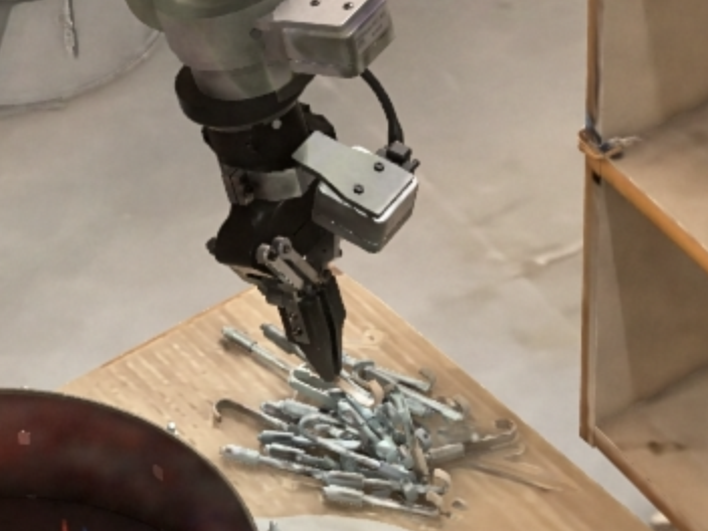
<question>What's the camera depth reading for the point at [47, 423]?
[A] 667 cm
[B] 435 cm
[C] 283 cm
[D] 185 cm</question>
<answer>D</answer>
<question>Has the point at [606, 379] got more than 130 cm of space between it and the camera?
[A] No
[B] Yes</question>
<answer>B</answer>
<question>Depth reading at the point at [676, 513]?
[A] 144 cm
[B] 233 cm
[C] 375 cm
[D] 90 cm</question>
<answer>B</answer>
